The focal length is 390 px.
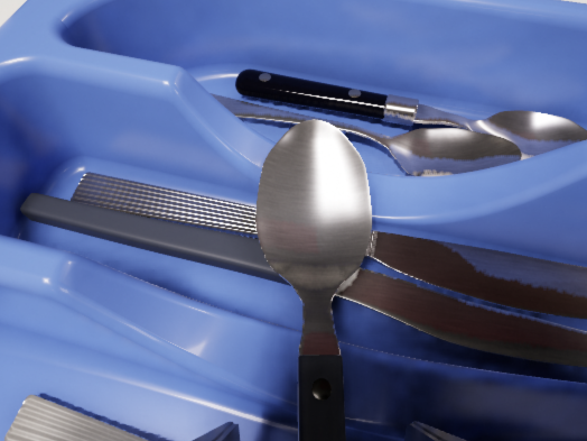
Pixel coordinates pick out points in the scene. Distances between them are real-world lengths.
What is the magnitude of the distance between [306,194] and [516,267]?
0.075m

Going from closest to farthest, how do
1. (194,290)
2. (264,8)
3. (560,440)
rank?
(560,440) → (194,290) → (264,8)

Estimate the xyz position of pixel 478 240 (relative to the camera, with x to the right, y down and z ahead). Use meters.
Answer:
(0.065, 0.007, 0.135)

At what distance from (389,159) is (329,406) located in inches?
4.01

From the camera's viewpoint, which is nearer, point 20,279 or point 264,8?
point 20,279

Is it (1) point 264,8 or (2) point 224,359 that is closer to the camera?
(2) point 224,359

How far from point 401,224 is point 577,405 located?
73 millimetres

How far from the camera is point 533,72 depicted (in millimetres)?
153

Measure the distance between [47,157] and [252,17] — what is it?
9.8 centimetres

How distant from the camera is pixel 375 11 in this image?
0.152 meters

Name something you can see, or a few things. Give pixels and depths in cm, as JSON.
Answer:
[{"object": "teaspoon", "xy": [536, 129], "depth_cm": 16.2}, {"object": "knife", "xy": [455, 312], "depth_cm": 12.3}, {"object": "silver spoon", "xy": [292, 217], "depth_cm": 13.4}]

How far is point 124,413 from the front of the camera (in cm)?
11.2

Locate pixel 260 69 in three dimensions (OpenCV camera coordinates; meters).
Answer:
(-0.015, -0.070, 0.185)

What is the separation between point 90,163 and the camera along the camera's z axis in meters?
0.159

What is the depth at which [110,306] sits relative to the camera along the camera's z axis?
95 millimetres

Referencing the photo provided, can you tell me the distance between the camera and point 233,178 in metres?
0.144

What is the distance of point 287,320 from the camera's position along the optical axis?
0.126 meters

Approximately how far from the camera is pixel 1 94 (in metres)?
0.129
